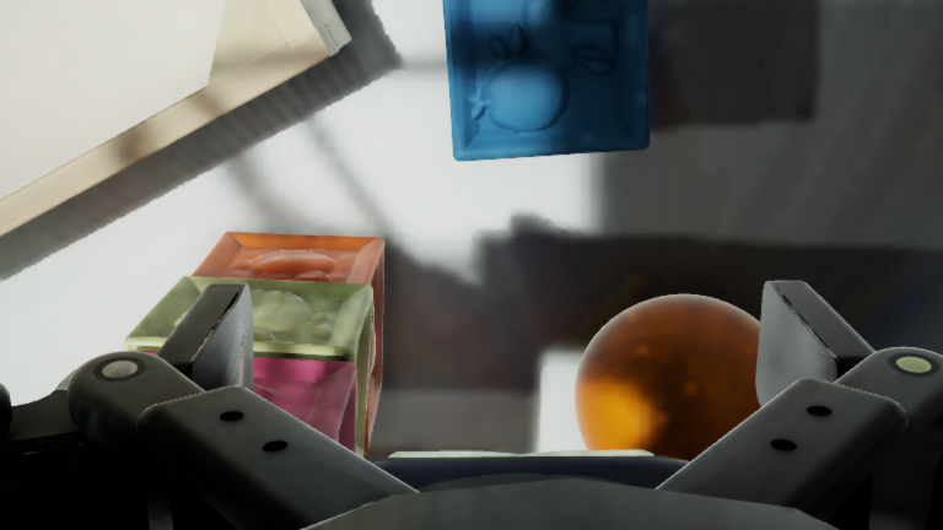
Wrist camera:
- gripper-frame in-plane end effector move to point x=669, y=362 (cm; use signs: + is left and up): [-5, -5]
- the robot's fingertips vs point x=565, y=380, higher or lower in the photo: higher
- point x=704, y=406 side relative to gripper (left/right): right
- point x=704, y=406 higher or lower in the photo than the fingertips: lower
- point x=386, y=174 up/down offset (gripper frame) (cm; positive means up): -1
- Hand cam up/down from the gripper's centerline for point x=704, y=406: down
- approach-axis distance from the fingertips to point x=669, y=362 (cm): 10
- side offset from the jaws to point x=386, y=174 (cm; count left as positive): 3
